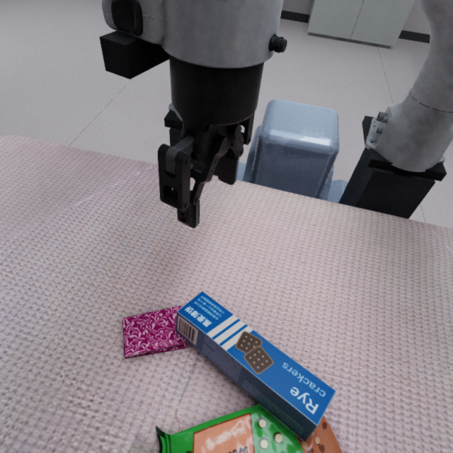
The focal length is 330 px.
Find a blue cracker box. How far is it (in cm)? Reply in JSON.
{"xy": [245, 350], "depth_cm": 39.9}
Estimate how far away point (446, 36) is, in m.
0.58
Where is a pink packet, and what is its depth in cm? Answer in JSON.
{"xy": [150, 333], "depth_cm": 45.5}
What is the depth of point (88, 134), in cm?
196.3
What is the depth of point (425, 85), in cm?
64.9
